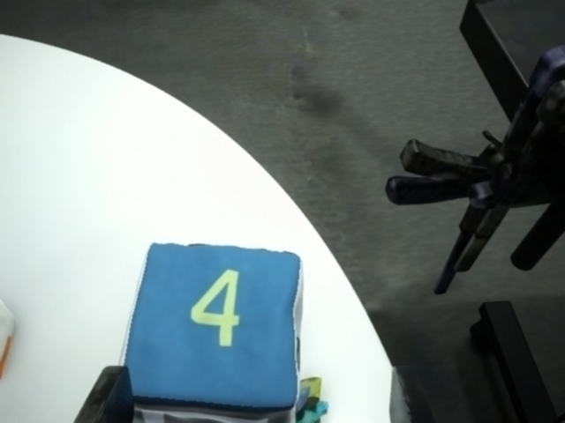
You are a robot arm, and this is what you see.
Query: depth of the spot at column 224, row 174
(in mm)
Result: 388 millimetres
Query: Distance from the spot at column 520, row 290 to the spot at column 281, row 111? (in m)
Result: 0.851 metres
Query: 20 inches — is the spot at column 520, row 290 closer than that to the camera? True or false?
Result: False
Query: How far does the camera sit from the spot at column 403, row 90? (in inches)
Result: 64.5 inches
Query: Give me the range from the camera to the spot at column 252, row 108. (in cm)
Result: 155.7 centimetres
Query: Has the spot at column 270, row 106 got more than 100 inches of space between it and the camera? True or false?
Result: False
